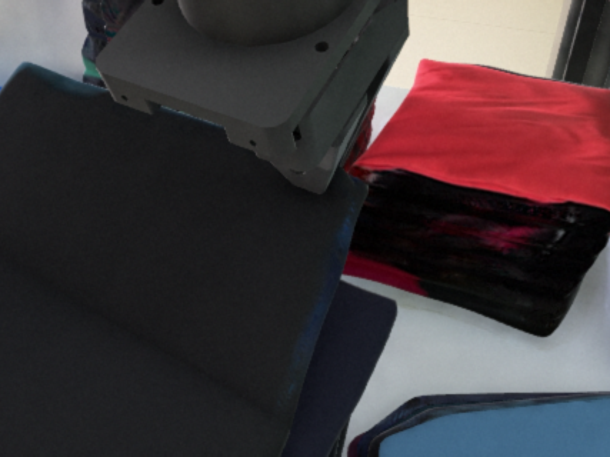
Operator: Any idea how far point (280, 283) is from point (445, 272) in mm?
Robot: 140 millimetres
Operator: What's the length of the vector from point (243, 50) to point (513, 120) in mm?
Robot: 266 millimetres
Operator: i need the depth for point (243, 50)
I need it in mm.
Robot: 204 millimetres
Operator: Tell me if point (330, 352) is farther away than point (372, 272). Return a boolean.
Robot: false
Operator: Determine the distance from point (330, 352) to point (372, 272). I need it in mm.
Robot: 117 millimetres
